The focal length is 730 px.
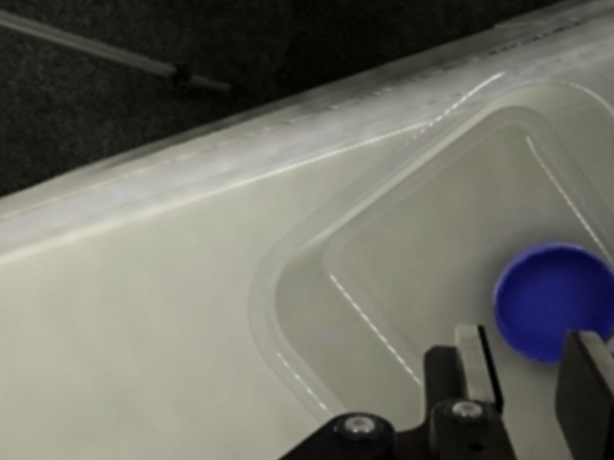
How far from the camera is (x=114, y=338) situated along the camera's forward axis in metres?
0.268

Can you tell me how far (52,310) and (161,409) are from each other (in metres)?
0.054

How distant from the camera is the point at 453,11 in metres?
1.075

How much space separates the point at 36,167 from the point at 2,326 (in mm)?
1004

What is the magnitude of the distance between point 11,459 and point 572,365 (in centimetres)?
22.7

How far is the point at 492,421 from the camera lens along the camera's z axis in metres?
0.116

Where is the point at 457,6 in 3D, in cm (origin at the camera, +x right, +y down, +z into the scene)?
(21.9, -32.3, 107.2)

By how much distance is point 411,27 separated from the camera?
3.569ft

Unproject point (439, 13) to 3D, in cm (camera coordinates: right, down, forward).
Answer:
(19.5, -31.4, 107.8)

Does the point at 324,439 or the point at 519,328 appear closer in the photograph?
the point at 324,439

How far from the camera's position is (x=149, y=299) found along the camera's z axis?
26.2 cm

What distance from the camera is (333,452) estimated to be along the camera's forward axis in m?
0.109

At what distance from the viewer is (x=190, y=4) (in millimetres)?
1119

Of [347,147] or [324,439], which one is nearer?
[324,439]

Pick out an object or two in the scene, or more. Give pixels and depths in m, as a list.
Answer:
- blue cap (549, 275): 0.238 m

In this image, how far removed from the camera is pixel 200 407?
27.1 cm

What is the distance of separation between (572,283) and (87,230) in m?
0.166
